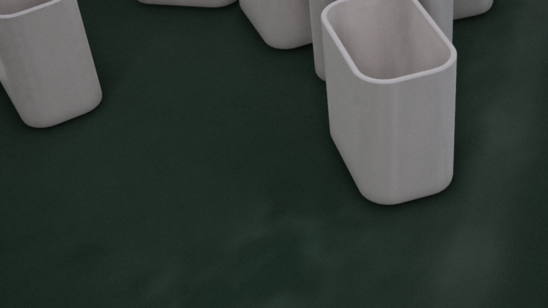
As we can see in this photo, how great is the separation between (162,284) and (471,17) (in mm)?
150

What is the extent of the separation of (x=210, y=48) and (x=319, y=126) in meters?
0.060

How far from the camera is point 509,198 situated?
0.252 metres

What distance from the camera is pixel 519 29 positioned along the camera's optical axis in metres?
0.313

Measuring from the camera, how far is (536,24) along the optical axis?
314 millimetres

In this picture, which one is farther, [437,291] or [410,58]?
[410,58]

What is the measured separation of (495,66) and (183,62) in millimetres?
104

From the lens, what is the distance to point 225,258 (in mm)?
246

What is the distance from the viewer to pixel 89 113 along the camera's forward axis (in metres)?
0.301

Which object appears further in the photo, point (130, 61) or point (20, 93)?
point (130, 61)

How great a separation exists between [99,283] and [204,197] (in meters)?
0.040

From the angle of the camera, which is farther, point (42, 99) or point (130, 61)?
point (130, 61)

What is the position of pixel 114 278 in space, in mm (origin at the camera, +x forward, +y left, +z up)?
(244, 42, -33)

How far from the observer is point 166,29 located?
335 mm

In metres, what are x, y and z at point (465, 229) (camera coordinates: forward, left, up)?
(0.245, -0.051, -0.020)

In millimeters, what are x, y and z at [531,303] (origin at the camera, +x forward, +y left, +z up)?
(224, -62, -36)

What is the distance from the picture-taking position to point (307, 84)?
0.301 m

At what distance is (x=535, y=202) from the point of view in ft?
0.819

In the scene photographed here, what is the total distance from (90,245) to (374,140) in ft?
0.272

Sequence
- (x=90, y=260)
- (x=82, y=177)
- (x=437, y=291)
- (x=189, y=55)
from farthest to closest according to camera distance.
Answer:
(x=189, y=55) > (x=82, y=177) > (x=90, y=260) > (x=437, y=291)

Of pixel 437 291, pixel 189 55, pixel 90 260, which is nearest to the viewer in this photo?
pixel 437 291

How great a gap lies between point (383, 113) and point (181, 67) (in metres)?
0.103

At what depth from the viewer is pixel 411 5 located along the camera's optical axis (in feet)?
0.840
